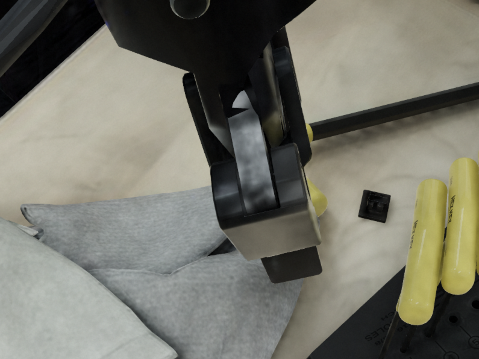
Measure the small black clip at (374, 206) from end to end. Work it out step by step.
Actual size: about 1.7 cm
Edges: (360, 203), (388, 209)
Size in the image = sqrt((388 - 360)^2 + (209 - 203)^2) = 29 px
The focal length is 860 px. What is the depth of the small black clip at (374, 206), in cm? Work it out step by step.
Distance from the camera = focal length * actual size / size in the image = 860 * 1.7 / 29 = 50.4 cm
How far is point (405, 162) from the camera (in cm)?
56.1
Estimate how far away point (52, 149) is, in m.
0.554
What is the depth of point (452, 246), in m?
0.353
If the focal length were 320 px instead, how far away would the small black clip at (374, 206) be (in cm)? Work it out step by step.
Distance from the camera = focal length * actual size / size in the image = 320 * 1.7 / 29 = 18.8 cm
